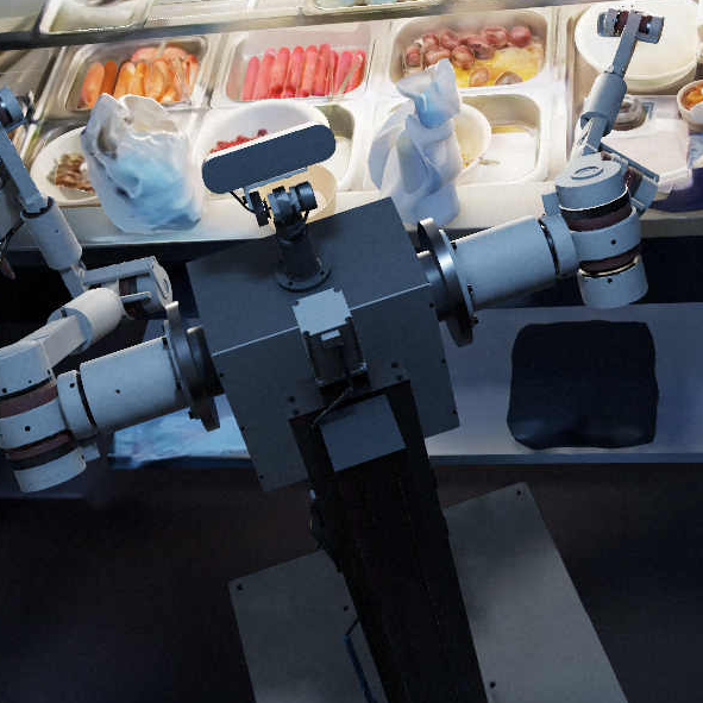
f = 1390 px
Q: what depth is the white draped form seen at (420,146) at
Give it in cm. Format: JSON
A: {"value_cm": 221}
Q: what depth is the spot at pixel (395,428) at
Give it in cm. Format: JSON
A: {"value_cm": 150}
Q: what depth is the spot at pixel (231,111) at
Give it in cm. Format: JSON
A: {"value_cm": 262}
Q: what depth is the spot at pixel (174,81) at
Give it in cm. Format: JSON
A: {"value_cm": 277}
Q: what depth is the spot at pixel (610,277) at
Give it in cm. Format: JSON
A: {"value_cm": 173}
